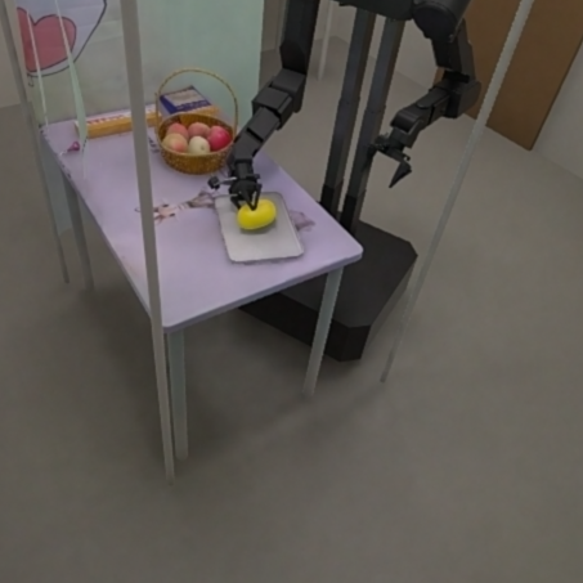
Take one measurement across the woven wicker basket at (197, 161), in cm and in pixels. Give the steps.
Real size ≈ 31.2 cm
Edge pixels: (196, 68), (196, 175)
Size in pixels = 175 − 68 = 107 px
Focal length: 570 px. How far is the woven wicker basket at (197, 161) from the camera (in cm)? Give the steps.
Distance from the camera = focal length × real size ÷ size in pixels = 570 × 31.2 ÷ 107 = 166.2 cm
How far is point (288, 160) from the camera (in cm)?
326.0
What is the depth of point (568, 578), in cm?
177.1
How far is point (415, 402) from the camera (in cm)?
217.6
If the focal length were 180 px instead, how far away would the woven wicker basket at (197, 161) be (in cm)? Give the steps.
Distance from the camera = focal length × real size ÷ size in pixels = 180 × 31.2 ÷ 107 = 52.5 cm
